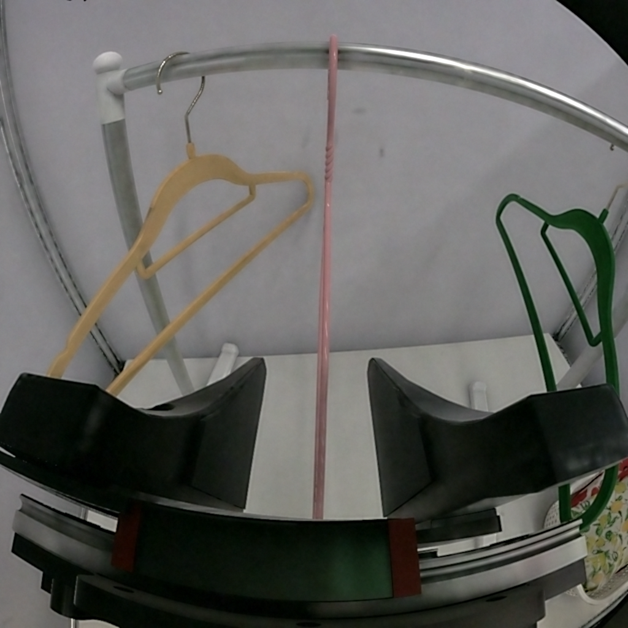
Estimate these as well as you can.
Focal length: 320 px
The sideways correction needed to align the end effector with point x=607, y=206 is 23cm right.
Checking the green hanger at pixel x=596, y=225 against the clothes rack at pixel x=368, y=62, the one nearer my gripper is the clothes rack.
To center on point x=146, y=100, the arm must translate left.
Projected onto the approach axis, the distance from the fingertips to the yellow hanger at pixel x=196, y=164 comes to 15cm.
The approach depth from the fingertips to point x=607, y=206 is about 9cm.
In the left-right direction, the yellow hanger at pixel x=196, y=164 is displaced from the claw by 9cm left.
